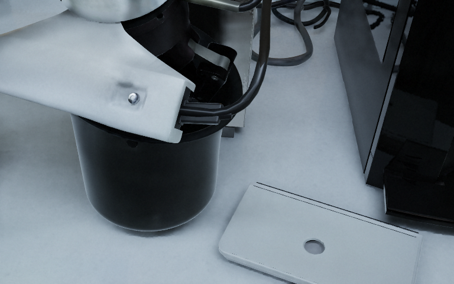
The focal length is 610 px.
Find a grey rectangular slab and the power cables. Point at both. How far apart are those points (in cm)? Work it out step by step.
Grey rectangular slab: at (273, 223), depth ≈ 58.6 cm
Power cables: at (291, 22), depth ≈ 91.9 cm
Difference in the image plane ≈ 26.4 cm
Depth difference = 91.9 − 58.6 = 33.3 cm
Straight-line distance = √(difference in the image plane² + depth difference²) = √(26.4² + 33.3²) = 42.5 cm
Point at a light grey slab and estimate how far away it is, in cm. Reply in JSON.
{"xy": [233, 257], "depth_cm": 55.5}
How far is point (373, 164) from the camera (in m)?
0.644
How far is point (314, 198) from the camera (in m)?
0.651
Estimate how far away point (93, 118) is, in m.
0.353
